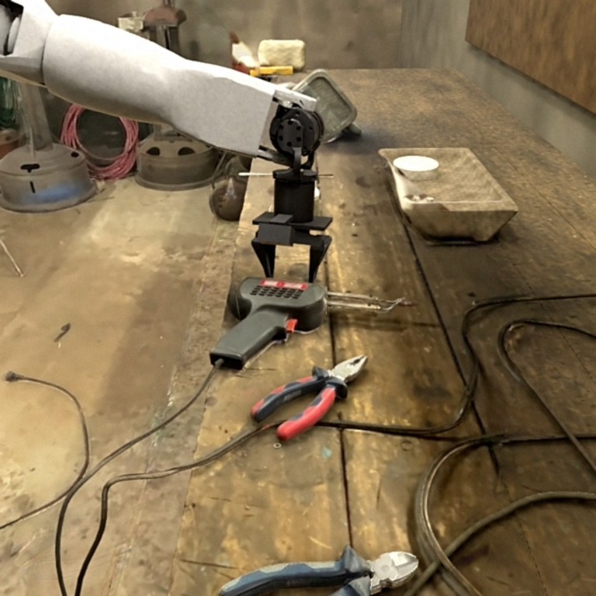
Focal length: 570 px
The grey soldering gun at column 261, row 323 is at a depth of 726 mm.
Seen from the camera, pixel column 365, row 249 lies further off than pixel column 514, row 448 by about 383 mm.
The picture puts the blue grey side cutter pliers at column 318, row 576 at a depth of 446 mm.
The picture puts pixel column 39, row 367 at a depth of 2095 mm.
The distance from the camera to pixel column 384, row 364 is 699 mm.
